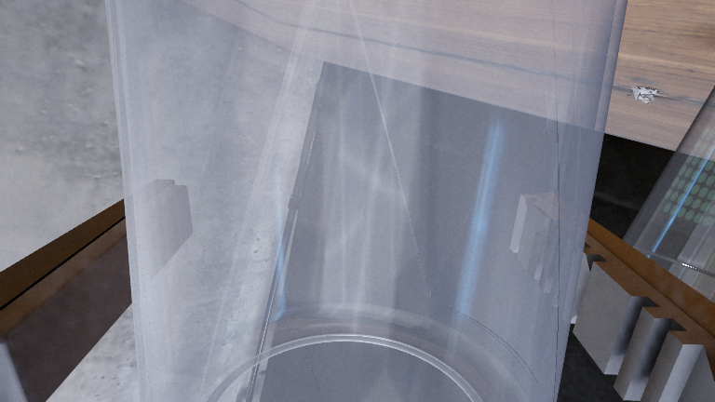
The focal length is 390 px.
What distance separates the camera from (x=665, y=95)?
279mm

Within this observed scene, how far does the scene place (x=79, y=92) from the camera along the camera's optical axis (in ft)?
1.90

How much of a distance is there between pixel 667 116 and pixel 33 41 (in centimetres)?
72.6

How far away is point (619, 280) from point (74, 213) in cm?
76.6

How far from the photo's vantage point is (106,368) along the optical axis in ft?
2.62

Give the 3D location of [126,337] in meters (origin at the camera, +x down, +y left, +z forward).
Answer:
(0.279, 0.473, 0.806)

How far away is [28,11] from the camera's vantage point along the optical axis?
0.50 meters

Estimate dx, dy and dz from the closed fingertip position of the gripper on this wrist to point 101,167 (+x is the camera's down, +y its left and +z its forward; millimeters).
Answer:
(-57, 416, 561)

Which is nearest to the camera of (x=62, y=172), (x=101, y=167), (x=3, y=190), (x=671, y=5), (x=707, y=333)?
(x=707, y=333)

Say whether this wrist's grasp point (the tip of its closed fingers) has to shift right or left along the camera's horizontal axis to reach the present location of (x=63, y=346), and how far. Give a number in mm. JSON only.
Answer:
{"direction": "left", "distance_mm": 33}

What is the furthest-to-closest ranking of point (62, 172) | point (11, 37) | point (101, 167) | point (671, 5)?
1. point (101, 167)
2. point (62, 172)
3. point (11, 37)
4. point (671, 5)

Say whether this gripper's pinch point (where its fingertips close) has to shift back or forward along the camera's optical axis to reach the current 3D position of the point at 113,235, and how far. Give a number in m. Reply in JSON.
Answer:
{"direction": "back", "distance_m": 0.024}

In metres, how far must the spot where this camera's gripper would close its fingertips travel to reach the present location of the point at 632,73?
0.27

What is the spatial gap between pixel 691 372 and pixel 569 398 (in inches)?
25.47

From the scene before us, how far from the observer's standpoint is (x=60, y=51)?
542 millimetres

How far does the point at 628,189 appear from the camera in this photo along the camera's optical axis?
0.52m

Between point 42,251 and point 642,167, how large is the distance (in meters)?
0.62

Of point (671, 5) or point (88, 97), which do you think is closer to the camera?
point (671, 5)

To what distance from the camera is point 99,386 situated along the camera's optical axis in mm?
803

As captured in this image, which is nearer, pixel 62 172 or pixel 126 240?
pixel 126 240

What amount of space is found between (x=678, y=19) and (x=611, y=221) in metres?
0.43

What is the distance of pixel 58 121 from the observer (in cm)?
57.2

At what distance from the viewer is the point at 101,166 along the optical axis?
25.23 inches

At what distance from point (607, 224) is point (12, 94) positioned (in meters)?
0.82

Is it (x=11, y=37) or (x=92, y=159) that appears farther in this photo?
(x=92, y=159)

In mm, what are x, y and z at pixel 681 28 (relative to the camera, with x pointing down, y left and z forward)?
(-77, -144, 175)

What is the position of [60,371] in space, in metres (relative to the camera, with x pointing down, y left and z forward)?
(0.020, 0.034, 0.045)
